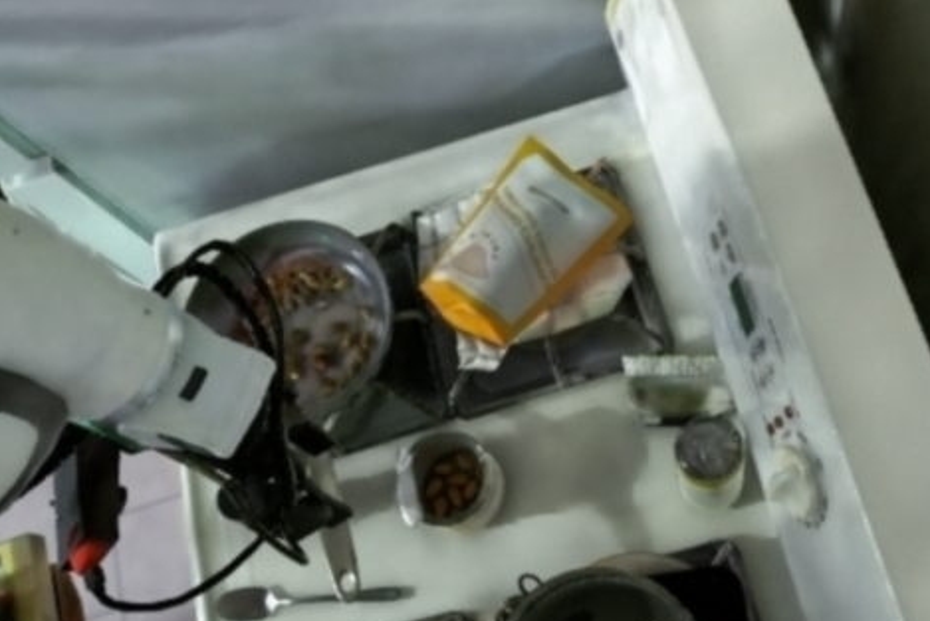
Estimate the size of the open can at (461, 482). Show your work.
Real size ≈ 9.6 cm
Opposite edges: (397, 482), (503, 482)
Size in pixels = 503 - 397 = 106 px
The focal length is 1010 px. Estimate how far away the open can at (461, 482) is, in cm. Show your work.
Distance = focal length · real size / size in pixels = 1010 · 9.6 / 106 = 91.5 cm
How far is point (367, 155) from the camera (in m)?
1.10
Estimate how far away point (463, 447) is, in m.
0.96
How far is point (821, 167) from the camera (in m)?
0.70
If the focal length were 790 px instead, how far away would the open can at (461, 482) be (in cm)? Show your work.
Distance = focal length · real size / size in pixels = 790 · 9.6 / 106 = 71.5 cm
